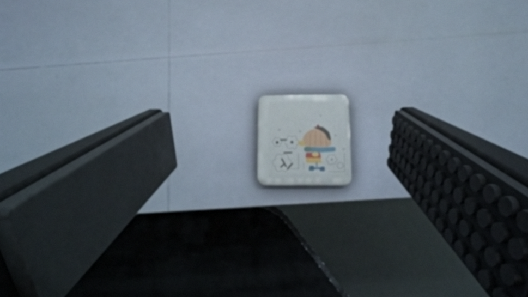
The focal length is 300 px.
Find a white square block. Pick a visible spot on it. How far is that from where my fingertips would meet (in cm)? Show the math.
Where the fingertips would meet: at (280, 129), depth ≈ 11.4 cm
White square block: at (292, 131), depth ≈ 18.4 cm
Forward = object depth − fingertip depth = 18.4 − 11.4 = 7.0 cm
Right of the fingertips ≈ 0.8 cm
Down from the fingertips ≈ -0.5 cm
Straight-line distance = √(forward² + right² + down²) = √(7.0² + 0.8² + (-0.5)²) = 7.1 cm
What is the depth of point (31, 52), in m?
0.204
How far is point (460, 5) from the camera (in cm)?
19.8
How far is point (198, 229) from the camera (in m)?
0.377
